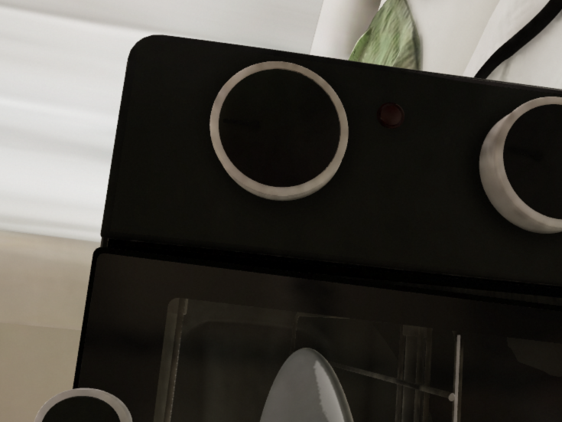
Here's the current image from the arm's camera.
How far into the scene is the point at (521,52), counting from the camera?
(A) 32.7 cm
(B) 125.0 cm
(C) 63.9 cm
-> (A)
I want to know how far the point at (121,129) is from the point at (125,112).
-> 0.6 cm.
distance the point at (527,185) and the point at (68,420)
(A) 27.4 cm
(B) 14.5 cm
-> (B)
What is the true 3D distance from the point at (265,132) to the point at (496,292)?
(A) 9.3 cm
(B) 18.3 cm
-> (A)
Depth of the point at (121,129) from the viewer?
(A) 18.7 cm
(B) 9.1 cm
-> (A)
